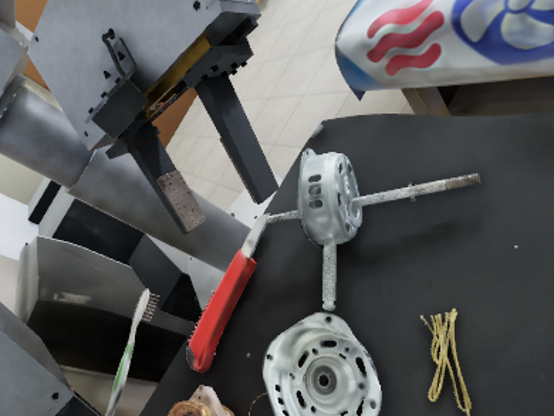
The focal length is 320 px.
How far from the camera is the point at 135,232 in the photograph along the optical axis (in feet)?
5.541

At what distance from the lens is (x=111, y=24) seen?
0.571ft

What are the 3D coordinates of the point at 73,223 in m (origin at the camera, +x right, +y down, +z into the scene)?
(-1.069, 0.080, 1.462)

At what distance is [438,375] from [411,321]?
0.127ft

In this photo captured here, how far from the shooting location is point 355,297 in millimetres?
282

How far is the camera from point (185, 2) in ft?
0.508

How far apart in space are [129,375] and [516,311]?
1.130 metres

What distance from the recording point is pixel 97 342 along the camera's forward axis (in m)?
0.915

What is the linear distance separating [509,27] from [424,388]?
1.244ft

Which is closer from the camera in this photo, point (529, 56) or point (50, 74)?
point (50, 74)

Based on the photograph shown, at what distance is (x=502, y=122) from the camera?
0.948ft

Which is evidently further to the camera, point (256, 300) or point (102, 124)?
point (256, 300)

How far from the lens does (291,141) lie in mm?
1654

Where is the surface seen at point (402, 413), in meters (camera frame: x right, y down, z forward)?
(0.078, 0.137, 0.223)

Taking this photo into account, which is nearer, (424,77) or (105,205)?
(424,77)

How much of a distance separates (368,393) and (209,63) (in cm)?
22.1

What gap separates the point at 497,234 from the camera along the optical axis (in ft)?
0.820
